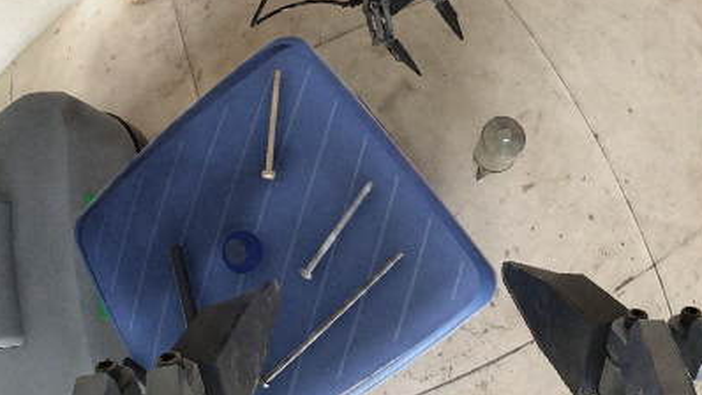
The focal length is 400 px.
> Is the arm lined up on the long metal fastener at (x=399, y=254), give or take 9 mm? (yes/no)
no
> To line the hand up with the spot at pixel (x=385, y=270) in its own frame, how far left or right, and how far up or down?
2 mm to the right / 26 mm down
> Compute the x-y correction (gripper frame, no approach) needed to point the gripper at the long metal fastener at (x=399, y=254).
10 mm to the right / 18 mm down
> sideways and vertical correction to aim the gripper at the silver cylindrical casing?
163 mm to the right / 18 mm up
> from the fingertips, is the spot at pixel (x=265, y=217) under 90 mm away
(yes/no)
no
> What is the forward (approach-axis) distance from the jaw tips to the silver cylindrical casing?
~341 mm
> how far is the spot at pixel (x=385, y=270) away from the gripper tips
~75 mm
